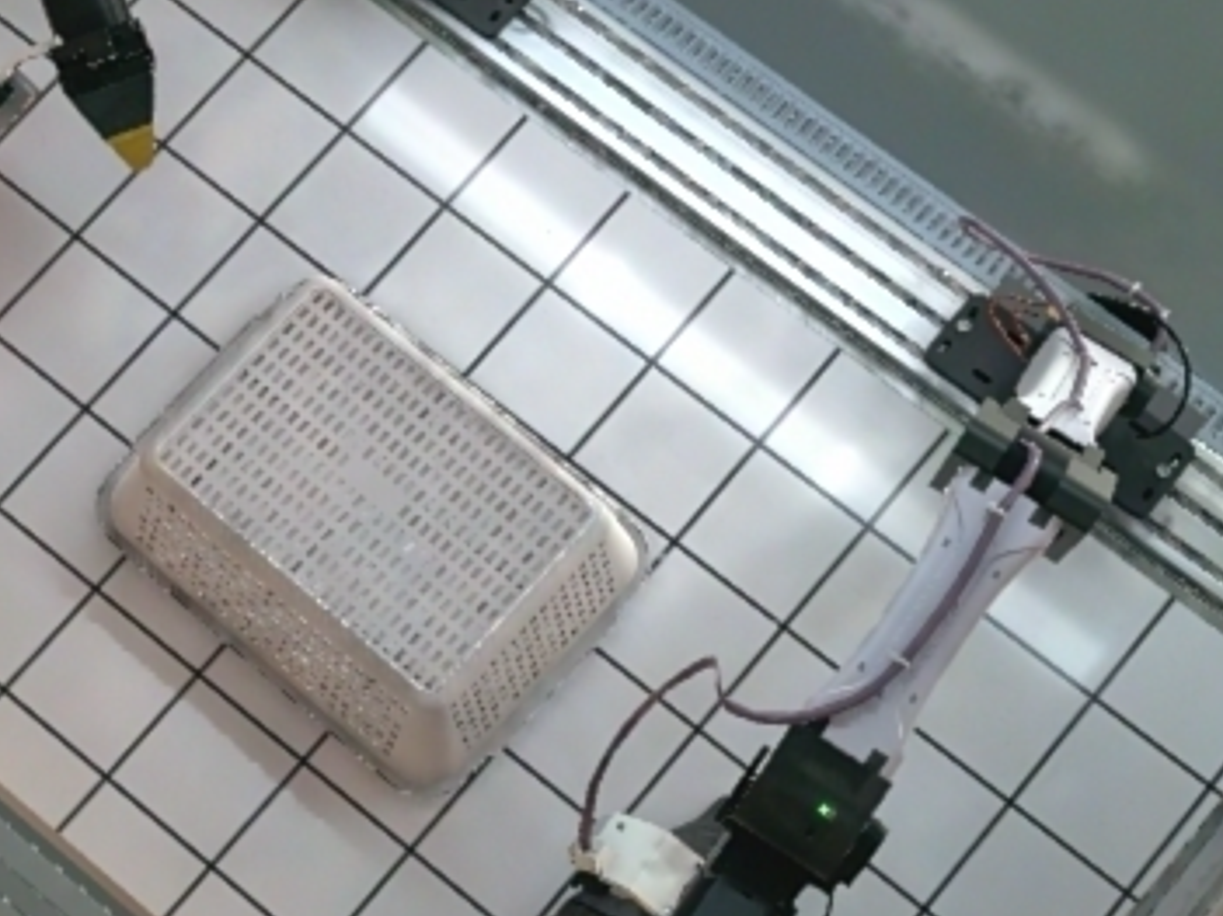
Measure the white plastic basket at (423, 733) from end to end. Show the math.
Physical span ~ 34.3 cm
Endpoints: (192, 378), (555, 689)
Span in the image = sqrt((555 - 192)**2 + (689 - 378)**2) = 478 px
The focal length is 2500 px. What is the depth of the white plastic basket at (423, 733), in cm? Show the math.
Distance from the camera = focal length * physical span / span in the image = 2500 * 34.3 / 478 = 179.4 cm
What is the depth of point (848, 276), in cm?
187.6
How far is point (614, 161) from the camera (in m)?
1.930
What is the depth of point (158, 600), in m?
1.824
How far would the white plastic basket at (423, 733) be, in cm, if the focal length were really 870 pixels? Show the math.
Distance from the camera = focal length * physical span / span in the image = 870 * 34.3 / 478 = 62.4 cm
